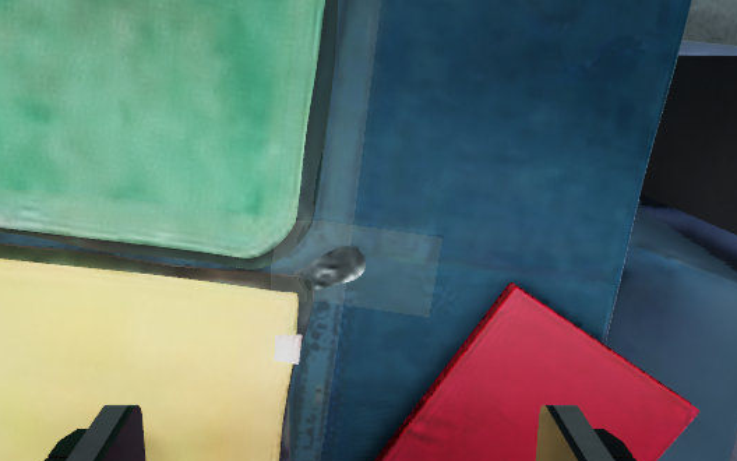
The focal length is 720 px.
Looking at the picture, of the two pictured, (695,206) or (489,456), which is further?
(695,206)

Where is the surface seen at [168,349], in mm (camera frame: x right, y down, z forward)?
(-127, 75, 449)

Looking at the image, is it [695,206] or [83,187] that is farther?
[695,206]

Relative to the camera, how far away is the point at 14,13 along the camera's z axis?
0.395m

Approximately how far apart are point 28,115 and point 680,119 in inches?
22.54

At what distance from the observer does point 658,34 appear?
0.430 m

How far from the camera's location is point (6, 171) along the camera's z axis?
414mm

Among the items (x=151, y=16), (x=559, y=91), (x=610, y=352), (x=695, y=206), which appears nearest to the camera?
(x=151, y=16)

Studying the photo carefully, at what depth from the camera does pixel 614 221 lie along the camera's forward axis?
0.456m

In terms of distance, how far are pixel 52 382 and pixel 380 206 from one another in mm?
236

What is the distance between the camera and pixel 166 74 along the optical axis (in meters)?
0.407

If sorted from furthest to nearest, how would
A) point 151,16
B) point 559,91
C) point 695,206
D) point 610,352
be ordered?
point 695,206 > point 610,352 > point 559,91 > point 151,16

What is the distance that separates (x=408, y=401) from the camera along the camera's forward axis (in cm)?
47.5

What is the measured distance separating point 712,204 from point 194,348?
1.479 feet

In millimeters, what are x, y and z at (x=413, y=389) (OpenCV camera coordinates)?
(30, 104, 473)

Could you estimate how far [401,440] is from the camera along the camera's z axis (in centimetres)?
47.0

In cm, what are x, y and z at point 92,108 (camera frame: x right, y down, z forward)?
(-15.8, -7.0, 40.9)

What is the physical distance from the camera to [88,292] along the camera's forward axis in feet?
1.429

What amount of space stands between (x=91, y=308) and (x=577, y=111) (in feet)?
1.049

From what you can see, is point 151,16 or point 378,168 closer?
point 151,16

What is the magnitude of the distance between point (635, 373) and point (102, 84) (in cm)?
37.5

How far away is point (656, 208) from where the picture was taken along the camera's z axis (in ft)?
2.850

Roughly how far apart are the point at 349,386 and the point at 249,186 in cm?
14.7
